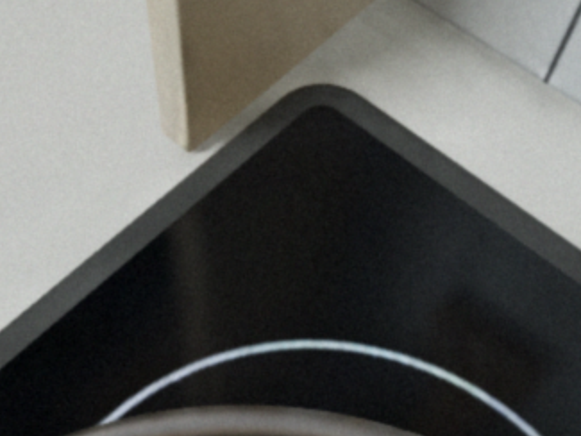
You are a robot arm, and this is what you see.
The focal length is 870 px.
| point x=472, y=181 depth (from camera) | 18.8 cm |
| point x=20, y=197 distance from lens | 18.4 cm |
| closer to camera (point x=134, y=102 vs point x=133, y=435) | point x=133, y=435 |
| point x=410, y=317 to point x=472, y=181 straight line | 3.6 cm |
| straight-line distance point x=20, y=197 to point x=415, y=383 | 9.1 cm |
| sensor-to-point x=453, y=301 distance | 17.2 cm |
